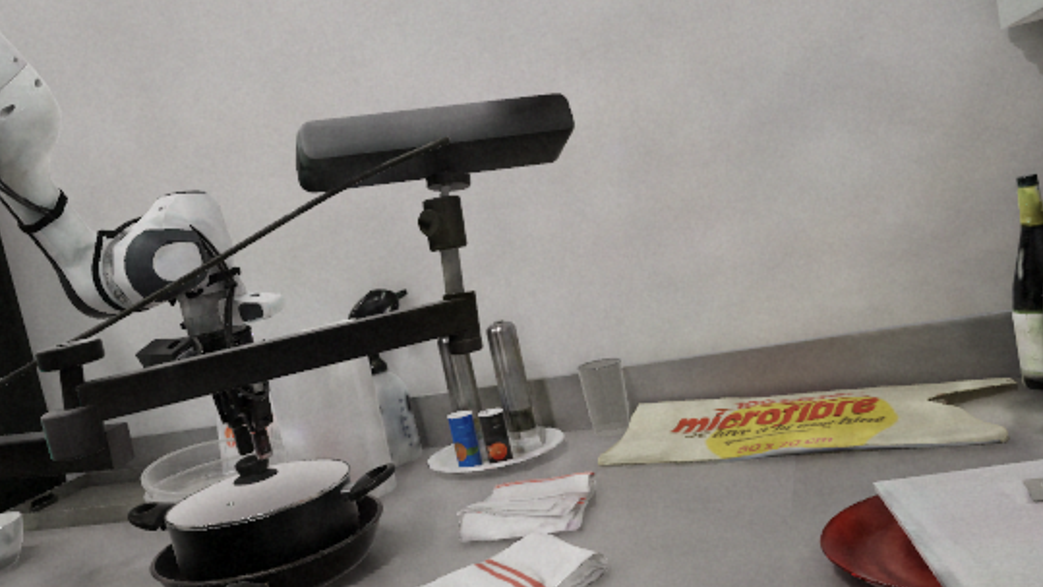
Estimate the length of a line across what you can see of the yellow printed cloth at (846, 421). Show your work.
Physical size ≈ 47.1 cm
Edges: (621, 438), (969, 413)
Size in pixels = √((969 − 621)² + (438 − 413)²) = 349 px
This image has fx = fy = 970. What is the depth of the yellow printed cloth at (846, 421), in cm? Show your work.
Depth = focal length × physical size ÷ size in pixels = 970 × 47.1 ÷ 349 = 130.9 cm
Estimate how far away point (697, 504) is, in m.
1.196
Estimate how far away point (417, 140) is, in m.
0.586
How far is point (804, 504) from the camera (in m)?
1.118
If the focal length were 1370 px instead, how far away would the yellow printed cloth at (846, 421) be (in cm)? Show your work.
Depth = focal length × physical size ÷ size in pixels = 1370 × 47.1 ÷ 349 = 184.9 cm
